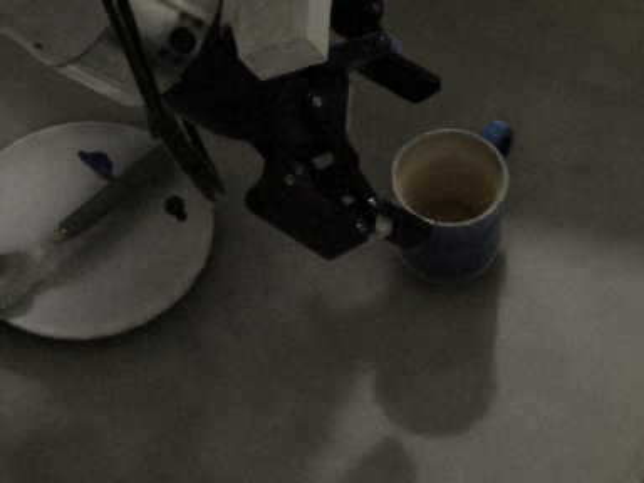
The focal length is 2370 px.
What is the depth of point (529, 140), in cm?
134.1
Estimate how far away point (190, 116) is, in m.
1.16
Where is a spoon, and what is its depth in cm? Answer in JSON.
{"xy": [158, 158], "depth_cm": 130.0}
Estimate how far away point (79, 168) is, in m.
1.32
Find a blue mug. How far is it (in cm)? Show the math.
Position in the image: (458, 252)
Endpoints: (436, 283), (455, 129)
Apparent size = √((455 − 436)² + (283 − 129)²) = 155 px
Real size ≈ 8.5 cm
Distance = focal length × real size ÷ apparent size = 2370 × 8.5 ÷ 155 = 130.0 cm
